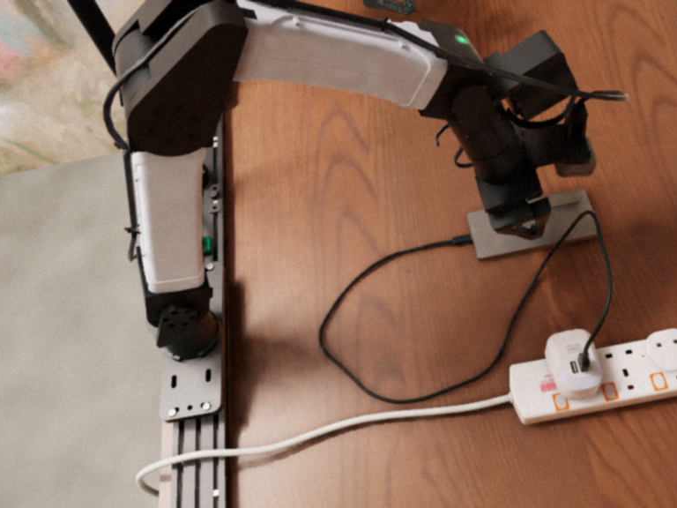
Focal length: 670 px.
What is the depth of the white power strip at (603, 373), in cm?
72.5
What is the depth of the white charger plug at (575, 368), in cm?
69.9
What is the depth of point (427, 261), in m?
0.861
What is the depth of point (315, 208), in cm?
92.5
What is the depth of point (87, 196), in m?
1.965
